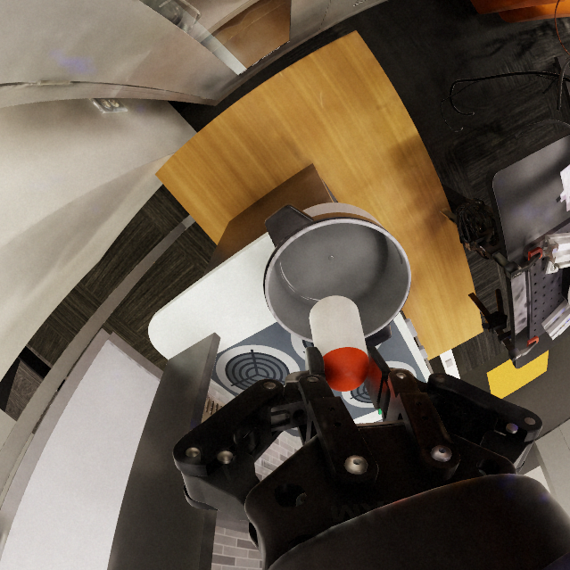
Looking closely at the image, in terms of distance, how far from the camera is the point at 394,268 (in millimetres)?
260

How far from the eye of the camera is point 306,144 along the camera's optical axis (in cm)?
69.7

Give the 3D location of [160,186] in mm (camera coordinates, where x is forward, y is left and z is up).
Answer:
(1066, 509, 405)

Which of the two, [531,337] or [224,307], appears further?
[531,337]

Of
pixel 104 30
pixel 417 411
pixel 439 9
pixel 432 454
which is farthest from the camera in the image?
pixel 439 9

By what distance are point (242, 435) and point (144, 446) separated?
9.61 inches

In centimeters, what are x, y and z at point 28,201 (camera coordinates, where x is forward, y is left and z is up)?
(25.8, 32.8, 11.2)

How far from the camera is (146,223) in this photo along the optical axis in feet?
3.784

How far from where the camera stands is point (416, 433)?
0.246 ft

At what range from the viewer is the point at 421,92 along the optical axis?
2.744ft

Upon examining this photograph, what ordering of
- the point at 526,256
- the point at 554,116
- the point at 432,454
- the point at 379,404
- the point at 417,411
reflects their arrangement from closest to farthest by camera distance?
the point at 432,454
the point at 417,411
the point at 379,404
the point at 526,256
the point at 554,116

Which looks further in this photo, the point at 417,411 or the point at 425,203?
the point at 425,203

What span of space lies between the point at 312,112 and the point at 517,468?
0.772 metres

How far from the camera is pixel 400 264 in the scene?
24.2cm

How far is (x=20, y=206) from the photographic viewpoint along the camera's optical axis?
244 millimetres

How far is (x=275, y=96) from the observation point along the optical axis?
62.7 cm

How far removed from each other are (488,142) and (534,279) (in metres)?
0.853

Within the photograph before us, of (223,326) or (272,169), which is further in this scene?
(272,169)

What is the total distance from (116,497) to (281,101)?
941 millimetres

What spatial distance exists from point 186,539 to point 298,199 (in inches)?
20.77

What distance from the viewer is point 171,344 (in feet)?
1.183

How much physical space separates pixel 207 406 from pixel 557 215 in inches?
26.82

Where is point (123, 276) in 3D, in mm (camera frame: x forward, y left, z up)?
(1305, 813, 48)
